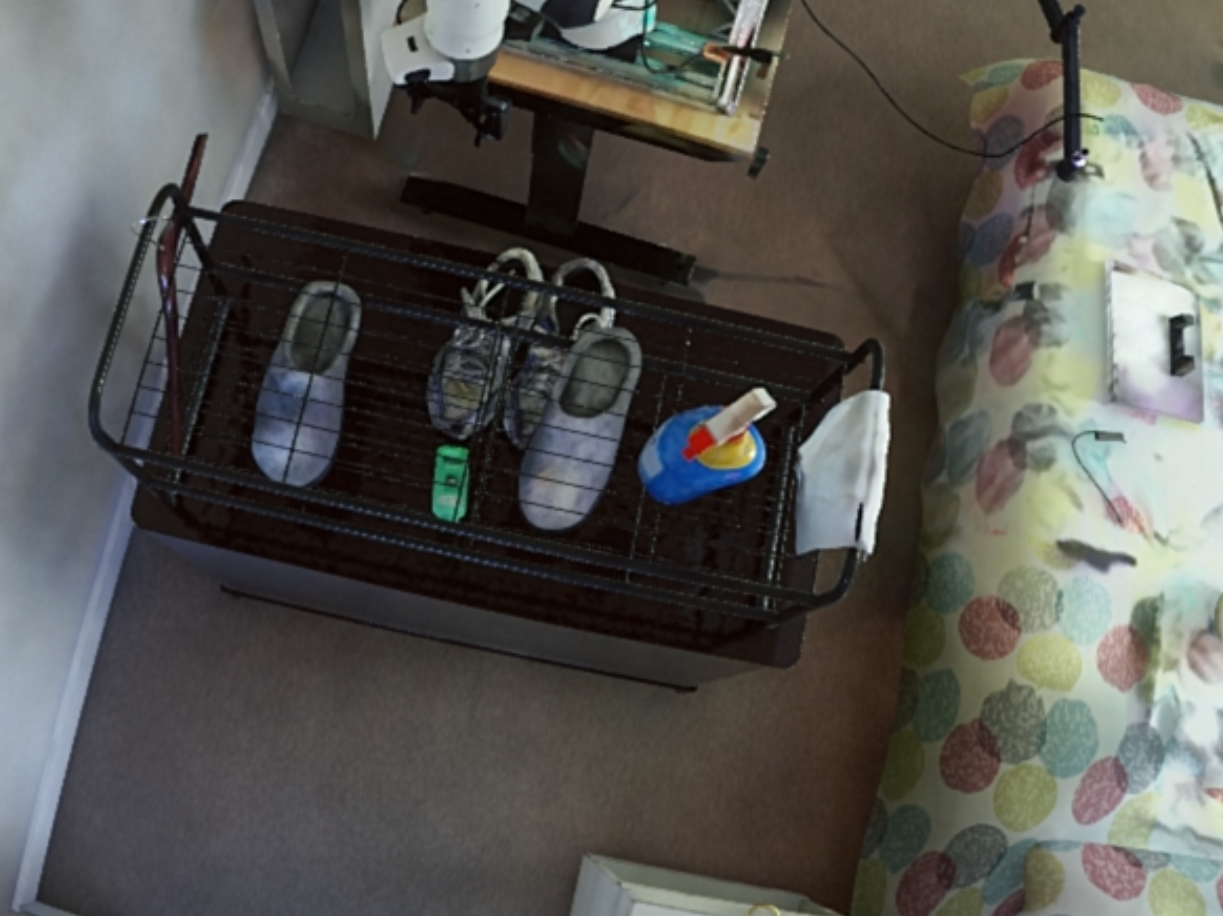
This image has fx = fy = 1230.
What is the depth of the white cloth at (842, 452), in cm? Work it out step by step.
Physical size ≈ 16.1 cm
Opposite edges: (833, 548), (847, 399)
Size in the image = √((847 - 833)² + (548 - 399)²) = 150 px
Distance from the camera = focal length × physical size / size in the image = 1230 × 16.1 / 150 = 132.0 cm
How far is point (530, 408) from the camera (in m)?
1.59
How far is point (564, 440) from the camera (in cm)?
140.8
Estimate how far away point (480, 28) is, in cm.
123.8
